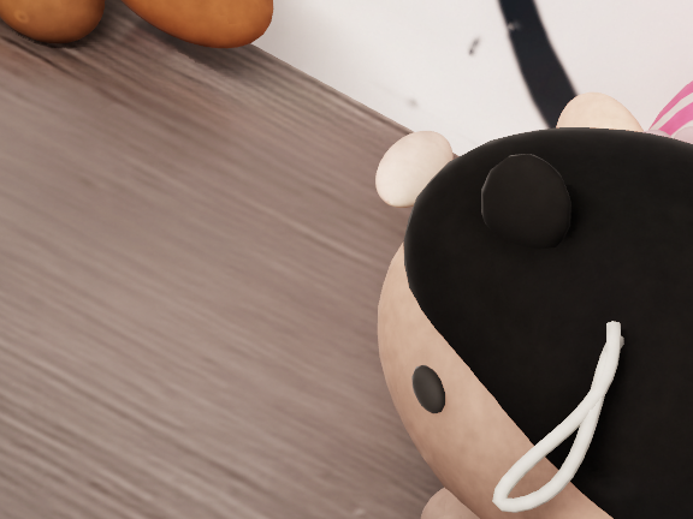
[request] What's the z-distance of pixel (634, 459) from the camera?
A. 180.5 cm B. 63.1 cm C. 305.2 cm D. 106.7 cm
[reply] B
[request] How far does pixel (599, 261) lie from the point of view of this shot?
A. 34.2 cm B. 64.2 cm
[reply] B
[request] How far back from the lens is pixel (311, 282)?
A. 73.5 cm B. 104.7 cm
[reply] A
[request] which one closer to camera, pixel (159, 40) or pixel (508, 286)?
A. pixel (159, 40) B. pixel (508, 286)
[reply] B
